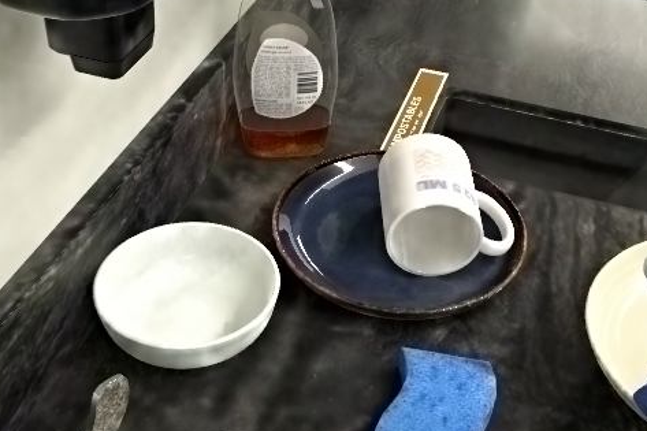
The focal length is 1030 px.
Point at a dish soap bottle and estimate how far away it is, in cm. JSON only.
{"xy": [290, 63], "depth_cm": 92.5}
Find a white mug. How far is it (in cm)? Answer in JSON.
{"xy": [417, 231], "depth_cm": 90.0}
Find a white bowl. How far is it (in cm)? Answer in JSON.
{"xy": [166, 312], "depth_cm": 80.8}
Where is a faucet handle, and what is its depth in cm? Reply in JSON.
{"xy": [104, 422], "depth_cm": 62.5}
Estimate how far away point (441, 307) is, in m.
0.826
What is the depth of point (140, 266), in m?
0.817
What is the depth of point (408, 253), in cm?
87.0
